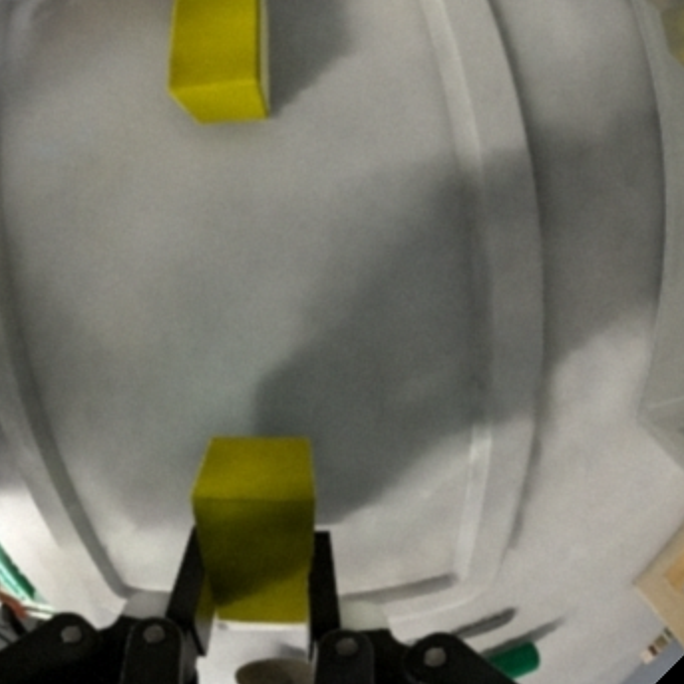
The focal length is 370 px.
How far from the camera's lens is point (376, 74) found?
0.09 metres

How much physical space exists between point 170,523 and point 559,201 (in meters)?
0.20

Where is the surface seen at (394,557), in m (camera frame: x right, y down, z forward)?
(0.025, 0.093, 0.142)

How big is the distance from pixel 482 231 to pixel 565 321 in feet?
0.19

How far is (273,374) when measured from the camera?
114 mm

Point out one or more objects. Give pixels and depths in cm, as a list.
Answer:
- yellow block (221, 36): 5.9 cm
- yellow brick (243, 549): 8.2 cm

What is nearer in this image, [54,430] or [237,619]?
[237,619]

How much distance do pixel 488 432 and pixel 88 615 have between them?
0.25m

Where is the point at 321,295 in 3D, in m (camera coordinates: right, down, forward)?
(-0.006, -0.014, 0.108)

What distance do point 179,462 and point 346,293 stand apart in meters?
0.08

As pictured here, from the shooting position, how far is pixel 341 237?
0.343 feet

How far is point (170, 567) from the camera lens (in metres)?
0.14

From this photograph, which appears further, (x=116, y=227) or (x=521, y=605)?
(x=521, y=605)

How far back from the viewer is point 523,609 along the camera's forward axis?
191 mm

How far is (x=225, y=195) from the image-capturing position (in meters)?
0.10

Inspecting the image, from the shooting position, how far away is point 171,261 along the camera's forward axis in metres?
0.10

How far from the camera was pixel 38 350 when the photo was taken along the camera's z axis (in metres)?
0.10

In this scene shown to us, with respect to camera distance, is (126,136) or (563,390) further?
(563,390)
